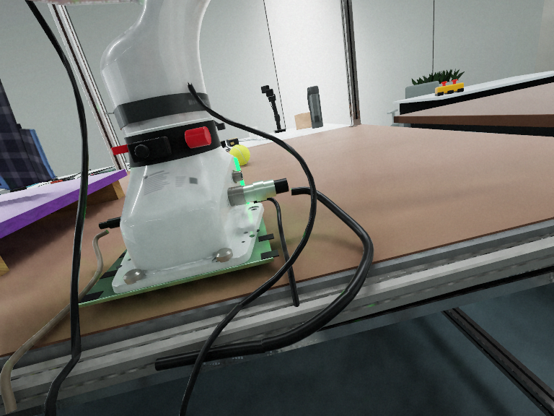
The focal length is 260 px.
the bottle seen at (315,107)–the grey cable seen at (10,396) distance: 169.5 cm
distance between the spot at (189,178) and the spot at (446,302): 28.9 cm
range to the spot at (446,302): 25.8 cm
